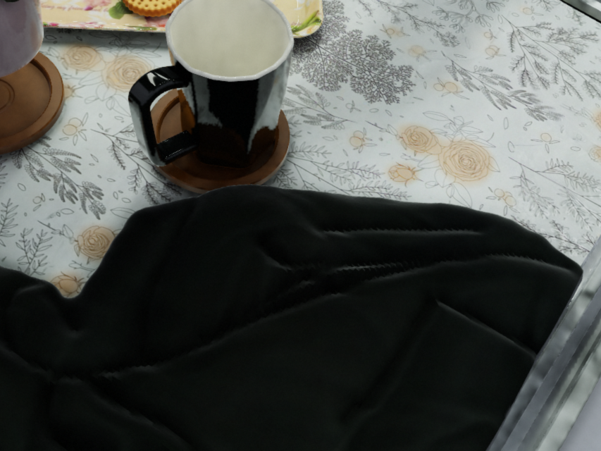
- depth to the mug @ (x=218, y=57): 24.9 inches.
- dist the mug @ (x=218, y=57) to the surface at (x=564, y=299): 11.9 inches.
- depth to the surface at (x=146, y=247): 22.2 inches.
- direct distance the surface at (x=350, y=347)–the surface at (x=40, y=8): 12.4 inches.
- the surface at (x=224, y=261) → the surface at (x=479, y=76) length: 12.2 inches.
